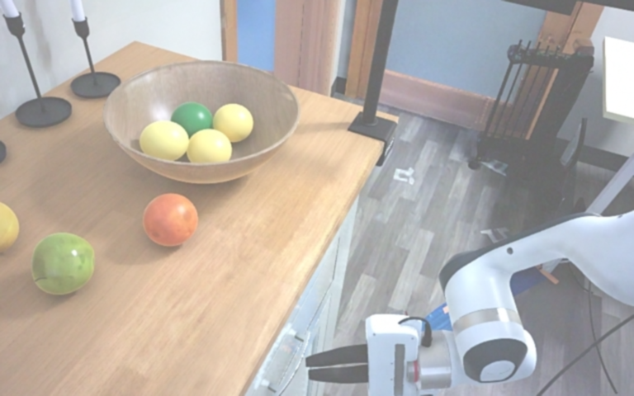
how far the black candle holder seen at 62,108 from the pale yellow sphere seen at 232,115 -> Approximately 387 mm.
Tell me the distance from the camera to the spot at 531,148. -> Approximately 2438 mm.
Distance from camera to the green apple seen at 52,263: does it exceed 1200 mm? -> No.
